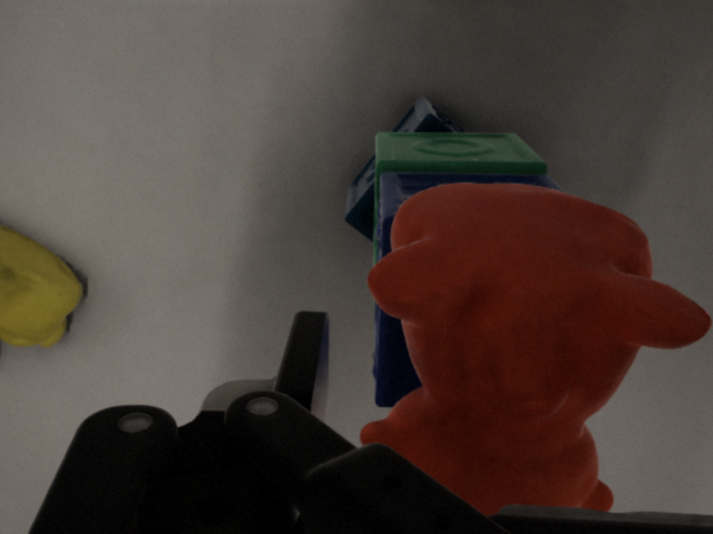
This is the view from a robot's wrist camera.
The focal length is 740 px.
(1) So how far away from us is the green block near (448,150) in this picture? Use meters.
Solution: 0.251
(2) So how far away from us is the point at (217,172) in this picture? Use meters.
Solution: 0.346
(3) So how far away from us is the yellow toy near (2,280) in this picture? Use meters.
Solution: 0.341
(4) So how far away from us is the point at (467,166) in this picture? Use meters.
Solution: 0.234
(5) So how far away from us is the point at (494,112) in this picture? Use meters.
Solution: 0.335
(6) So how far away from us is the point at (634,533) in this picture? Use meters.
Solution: 0.094
